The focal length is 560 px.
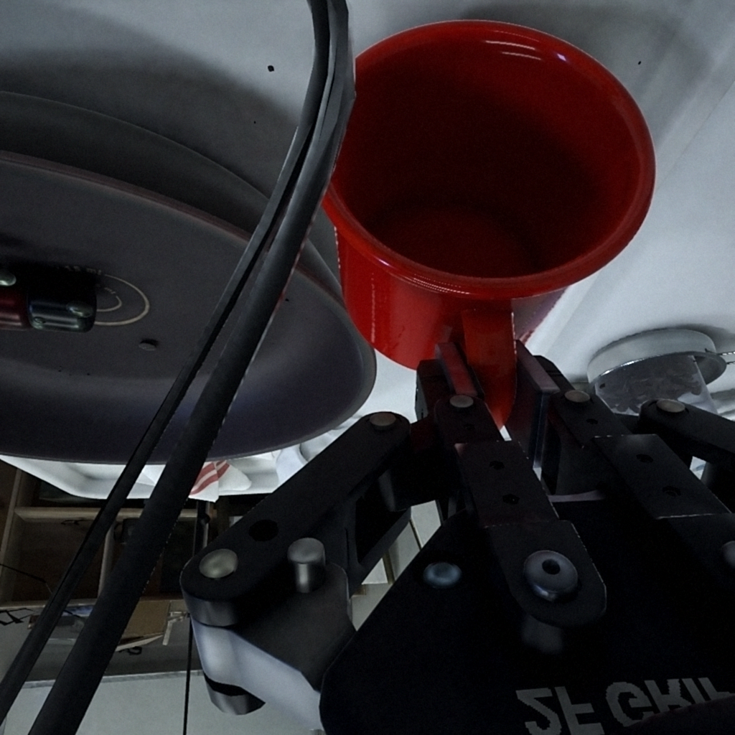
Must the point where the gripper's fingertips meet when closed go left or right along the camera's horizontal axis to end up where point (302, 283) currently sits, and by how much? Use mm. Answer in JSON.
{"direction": "left", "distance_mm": 58}

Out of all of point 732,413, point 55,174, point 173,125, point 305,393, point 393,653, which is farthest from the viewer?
point 732,413

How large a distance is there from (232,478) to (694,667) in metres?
0.572

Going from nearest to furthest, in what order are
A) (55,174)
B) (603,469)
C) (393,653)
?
(393,653) < (603,469) < (55,174)

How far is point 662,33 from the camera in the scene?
0.613 ft

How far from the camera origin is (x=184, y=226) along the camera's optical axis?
10.29 inches

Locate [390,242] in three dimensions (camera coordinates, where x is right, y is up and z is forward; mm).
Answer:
(9, 50, 226)

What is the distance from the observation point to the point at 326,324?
33.0cm

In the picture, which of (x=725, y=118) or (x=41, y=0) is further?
(x=725, y=118)

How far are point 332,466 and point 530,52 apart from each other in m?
0.136

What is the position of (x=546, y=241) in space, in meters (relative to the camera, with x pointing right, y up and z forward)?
(0.068, 0.048, 0.213)

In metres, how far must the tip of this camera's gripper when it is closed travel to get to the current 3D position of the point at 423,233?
0.079

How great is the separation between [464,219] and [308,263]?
2.64 inches

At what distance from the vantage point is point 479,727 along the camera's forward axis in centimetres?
6.2

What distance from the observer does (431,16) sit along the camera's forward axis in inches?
7.12

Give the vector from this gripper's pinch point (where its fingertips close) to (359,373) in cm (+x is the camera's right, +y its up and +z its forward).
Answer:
(-3.7, -0.2, 13.4)

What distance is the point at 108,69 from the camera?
0.193m

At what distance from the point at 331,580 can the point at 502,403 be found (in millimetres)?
78

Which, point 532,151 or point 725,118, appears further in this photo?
point 725,118

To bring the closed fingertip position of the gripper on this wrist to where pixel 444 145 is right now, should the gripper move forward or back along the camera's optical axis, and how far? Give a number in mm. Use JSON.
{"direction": "forward", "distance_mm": 33}

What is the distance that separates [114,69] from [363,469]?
173 mm

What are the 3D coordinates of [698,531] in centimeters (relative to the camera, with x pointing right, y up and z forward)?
(4.6, -2.3, 7.7)

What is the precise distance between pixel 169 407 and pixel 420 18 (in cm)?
17.2

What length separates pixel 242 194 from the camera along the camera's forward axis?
0.213 meters

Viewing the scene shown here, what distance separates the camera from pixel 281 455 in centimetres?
50.5

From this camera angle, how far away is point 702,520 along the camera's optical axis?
7.9 centimetres
